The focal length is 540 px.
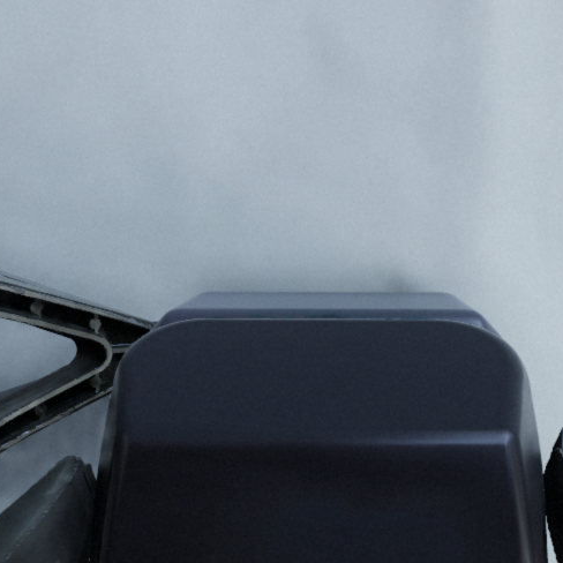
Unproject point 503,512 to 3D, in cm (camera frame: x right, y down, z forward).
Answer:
(3.4, 3.5, 7.9)

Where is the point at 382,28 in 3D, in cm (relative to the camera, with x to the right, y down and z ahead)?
(2.9, -7.1, 15.2)

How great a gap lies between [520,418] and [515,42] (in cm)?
11.1

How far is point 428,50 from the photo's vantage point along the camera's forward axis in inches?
5.97

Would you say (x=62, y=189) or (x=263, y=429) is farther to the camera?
(x=62, y=189)

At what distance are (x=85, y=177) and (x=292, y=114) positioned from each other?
64 millimetres

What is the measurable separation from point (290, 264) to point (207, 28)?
0.071 metres

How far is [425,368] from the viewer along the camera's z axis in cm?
9.9

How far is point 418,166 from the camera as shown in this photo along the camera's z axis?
0.155m

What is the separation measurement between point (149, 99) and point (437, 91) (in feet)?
0.272

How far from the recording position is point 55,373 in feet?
0.462

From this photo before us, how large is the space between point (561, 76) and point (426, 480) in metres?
0.125

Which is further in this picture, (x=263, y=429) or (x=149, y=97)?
(x=149, y=97)

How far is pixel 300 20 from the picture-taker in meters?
0.154

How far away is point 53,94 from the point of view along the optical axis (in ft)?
0.536

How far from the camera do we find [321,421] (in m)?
0.088

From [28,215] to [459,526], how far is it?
147 mm

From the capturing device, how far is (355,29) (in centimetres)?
15.3

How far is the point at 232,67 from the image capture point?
158mm

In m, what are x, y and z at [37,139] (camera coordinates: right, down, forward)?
(-0.071, -0.042, 0.165)
